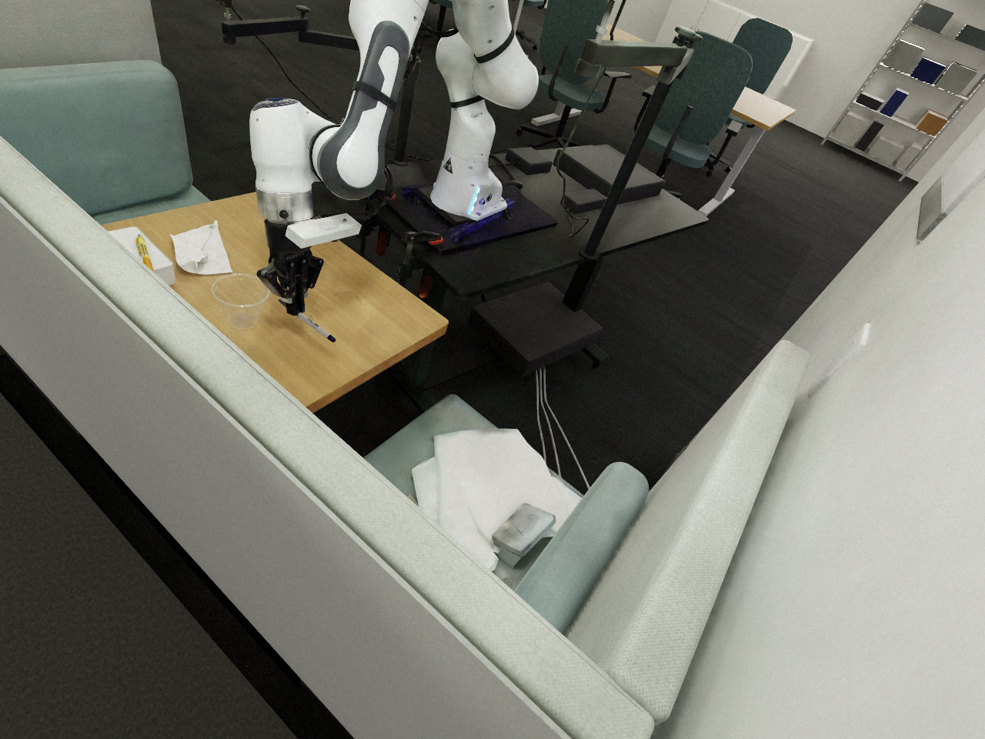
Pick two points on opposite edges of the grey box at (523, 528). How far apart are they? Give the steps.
Actual span ≈ 13.7 cm
Edge pixels: (497, 555), (542, 510)
Span in pixels = √((542 - 497)² + (555 - 510)²) = 64 px
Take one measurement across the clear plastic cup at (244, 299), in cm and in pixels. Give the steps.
Actual span ≈ 10.2 cm
Edge pixels: (230, 274), (257, 322)
Span in pixels = √((257 - 230)² + (322 - 274)²) = 55 px
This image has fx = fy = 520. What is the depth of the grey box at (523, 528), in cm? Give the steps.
Depth = focal length · actual span / span in pixels = 520 · 13.7 / 64 = 111.3 cm
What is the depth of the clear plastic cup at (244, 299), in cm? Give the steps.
Depth = focal length · actual span / span in pixels = 520 · 10.2 / 55 = 96.4 cm
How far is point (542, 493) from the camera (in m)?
1.235
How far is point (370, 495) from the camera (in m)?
0.468
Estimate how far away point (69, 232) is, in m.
0.599
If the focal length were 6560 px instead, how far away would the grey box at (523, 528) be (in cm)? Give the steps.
Depth = focal length · actual span / span in pixels = 6560 · 13.7 / 64 = 1404.2 cm
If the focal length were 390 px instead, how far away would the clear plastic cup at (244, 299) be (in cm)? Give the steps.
Depth = focal length · actual span / span in pixels = 390 · 10.2 / 55 = 72.3 cm
